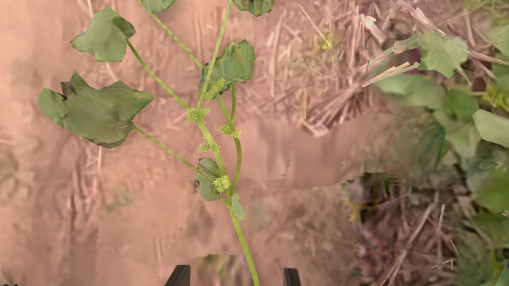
pointing at the green branch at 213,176: required horizontal and vertical move
(in meters) Answer in a sentence. Centering the claw on the green branch means moving it 0.044 m left and 0.026 m up.
Which is more near to the fingers, the fallen green leaf at 446,61 or the green leaf at 83,114? Answer in a sentence. Comparing the fallen green leaf at 446,61 with the green leaf at 83,114, the fingertips are nearer to the green leaf.
gripper-frame offset to the green plant sprig at 229,131? (in meters) Answer in a sentence. The move that takes the tool tip to the green plant sprig at 229,131, in its own frame, is 0.021 m left, 0.079 m up and 0.156 m forward.
How far is the surface at 114,58 laterally from where the fingertips are? (in meters) Answer in a sentence. The left/right gap between the gripper fingers and the surface at 114,58 measures 0.150 m left.
Say whether the surface at 193,116 is left of the gripper. Write 1 for yes and 0 for no. 1
Compared with the jaws, is the surface at 496,182 on the left or the right? Answer in a sentence. With the gripper as reference, the surface at 496,182 sits to the right.
Along the tool's pointing axis, how far past the tip is the green branch? (in meters) Answer in a sentence. Along the tool axis, the green branch sits beyond the tool tip by 0.189 m.
Up-down offset from the TCP line to the surface at 114,58, per the wrist camera? (in meters) Answer in a sentence. From the hand camera's perspective, the surface at 114,58 is offset from the gripper centerline by 0.160 m up.
